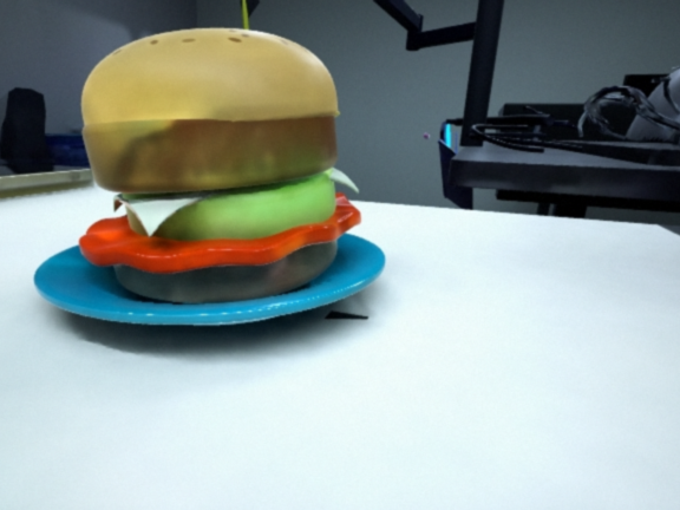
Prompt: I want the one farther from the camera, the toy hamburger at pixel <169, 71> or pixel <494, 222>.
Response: Pixel <494, 222>.

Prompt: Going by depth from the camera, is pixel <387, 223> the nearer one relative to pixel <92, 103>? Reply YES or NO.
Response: NO.

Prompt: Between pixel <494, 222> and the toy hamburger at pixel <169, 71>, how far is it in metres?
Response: 0.207 m.

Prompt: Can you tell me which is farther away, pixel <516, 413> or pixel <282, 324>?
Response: Pixel <282, 324>.

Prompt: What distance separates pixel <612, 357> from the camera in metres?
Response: 0.098 m.

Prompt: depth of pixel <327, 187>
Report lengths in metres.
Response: 0.107 m.

